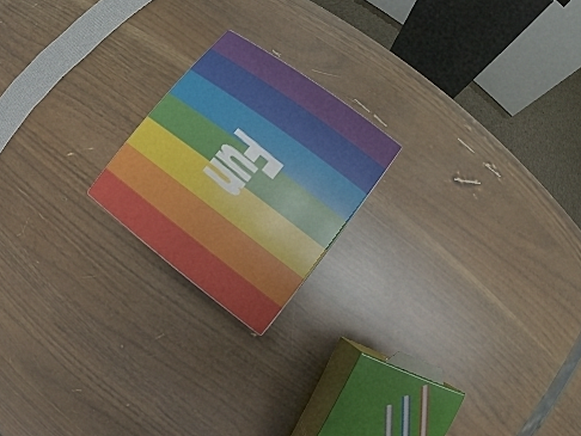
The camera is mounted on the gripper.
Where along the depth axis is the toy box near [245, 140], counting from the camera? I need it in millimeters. 131 mm
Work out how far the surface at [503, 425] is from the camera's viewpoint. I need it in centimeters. 24.6 cm
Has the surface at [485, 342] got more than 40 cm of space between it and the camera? no
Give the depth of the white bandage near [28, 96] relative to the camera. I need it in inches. 10.2 in
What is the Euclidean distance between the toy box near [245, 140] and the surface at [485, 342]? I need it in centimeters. 24.1 cm
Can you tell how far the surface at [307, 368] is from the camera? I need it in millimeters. 244 mm
